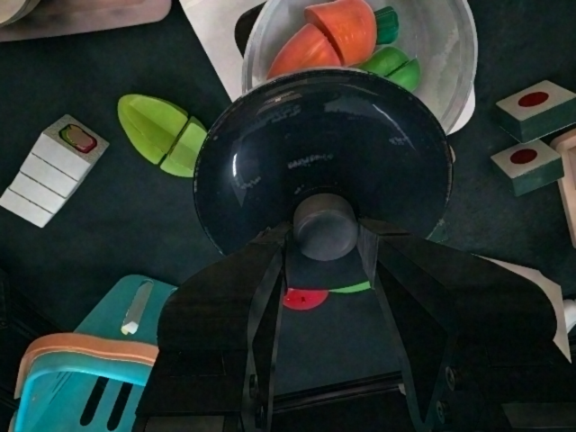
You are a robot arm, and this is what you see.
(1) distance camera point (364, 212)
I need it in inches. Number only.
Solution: 5.8
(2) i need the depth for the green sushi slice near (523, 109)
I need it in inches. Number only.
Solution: 9.8
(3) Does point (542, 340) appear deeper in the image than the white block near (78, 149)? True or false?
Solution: False.
